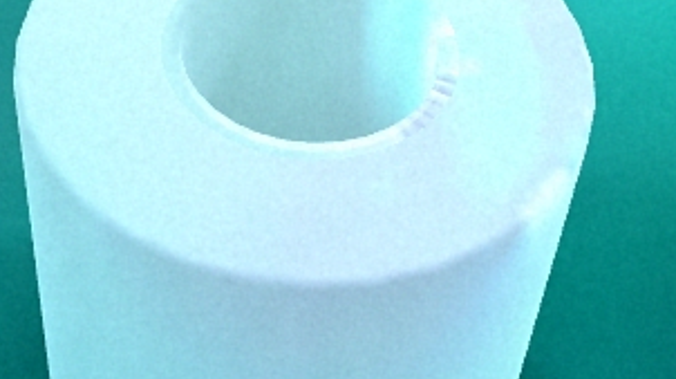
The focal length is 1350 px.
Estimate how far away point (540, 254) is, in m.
0.132
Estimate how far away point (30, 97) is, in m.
0.127
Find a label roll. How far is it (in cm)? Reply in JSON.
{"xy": [229, 350], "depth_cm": 12.2}
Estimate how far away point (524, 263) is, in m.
0.129
